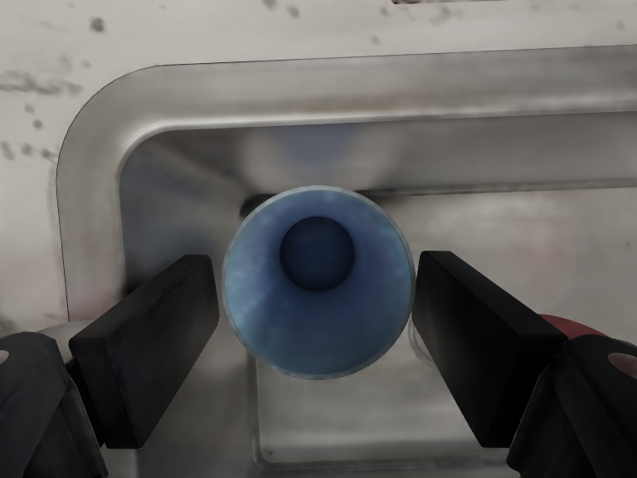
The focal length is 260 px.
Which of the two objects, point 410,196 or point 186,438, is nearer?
point 186,438

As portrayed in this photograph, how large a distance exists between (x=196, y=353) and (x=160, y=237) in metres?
0.034

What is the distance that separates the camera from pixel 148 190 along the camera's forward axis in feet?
0.228

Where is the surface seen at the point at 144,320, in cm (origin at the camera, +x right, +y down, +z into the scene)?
(-3.0, 1.4, 4.5)

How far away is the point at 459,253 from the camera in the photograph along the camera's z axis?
0.423 ft

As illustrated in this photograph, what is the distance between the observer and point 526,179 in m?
0.117

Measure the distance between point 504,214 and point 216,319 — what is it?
0.137 meters

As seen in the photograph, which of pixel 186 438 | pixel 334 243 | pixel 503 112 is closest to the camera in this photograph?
pixel 503 112

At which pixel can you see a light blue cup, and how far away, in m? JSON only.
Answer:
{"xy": [307, 319], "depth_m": 0.096}

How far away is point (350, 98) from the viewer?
2.30 inches

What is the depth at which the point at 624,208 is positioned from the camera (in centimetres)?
12.7

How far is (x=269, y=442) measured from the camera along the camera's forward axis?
0.444 feet

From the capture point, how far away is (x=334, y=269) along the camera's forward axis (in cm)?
12.7

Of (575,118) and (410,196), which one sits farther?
(410,196)

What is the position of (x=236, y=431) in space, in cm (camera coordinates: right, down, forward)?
(-3.6, 8.6, 11.6)

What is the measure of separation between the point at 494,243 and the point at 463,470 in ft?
0.377

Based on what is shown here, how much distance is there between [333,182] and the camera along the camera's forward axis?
0.361 ft

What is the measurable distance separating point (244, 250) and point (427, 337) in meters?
0.053
